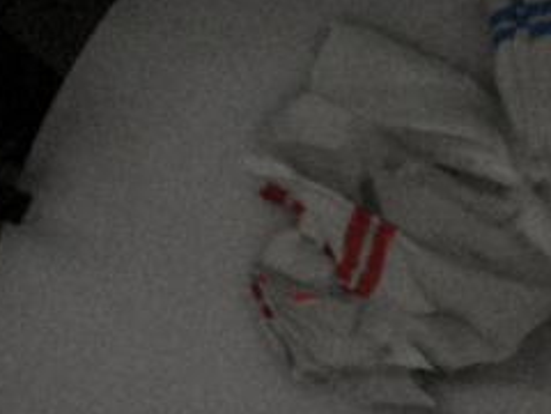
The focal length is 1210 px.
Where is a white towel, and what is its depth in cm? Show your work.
Pixel: (467, 198)
Edge pixels: (305, 381), (495, 96)
Size in the image = √((495 − 305)² + (381 − 96)²) = 343 px
Real size ≈ 20.8 cm
Depth = focal length × real size ÷ size in the image = 1210 × 20.8 ÷ 343 = 73.4 cm
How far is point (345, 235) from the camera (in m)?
0.646
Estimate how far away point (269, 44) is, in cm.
79.0
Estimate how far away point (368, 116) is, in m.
0.740
